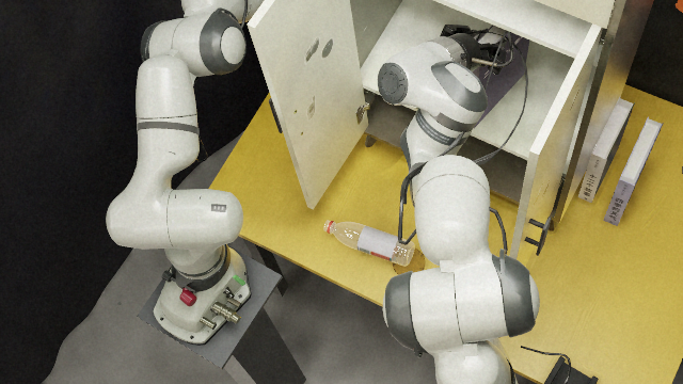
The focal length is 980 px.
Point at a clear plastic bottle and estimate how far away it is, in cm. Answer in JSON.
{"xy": [345, 233], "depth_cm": 232.2}
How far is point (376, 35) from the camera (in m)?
2.18
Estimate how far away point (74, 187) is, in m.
2.73
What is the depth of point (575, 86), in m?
1.51
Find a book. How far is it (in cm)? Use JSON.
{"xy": [630, 173], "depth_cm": 211.4}
